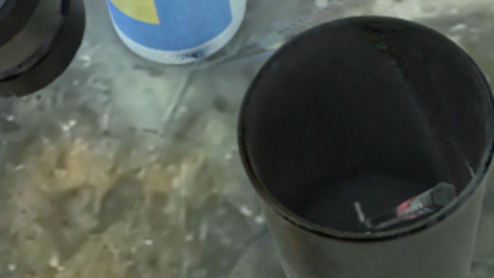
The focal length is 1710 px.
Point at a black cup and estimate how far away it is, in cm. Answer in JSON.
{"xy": [422, 118], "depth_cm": 75.4}
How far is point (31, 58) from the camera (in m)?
0.66
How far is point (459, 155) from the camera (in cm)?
74.7
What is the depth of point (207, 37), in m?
0.85
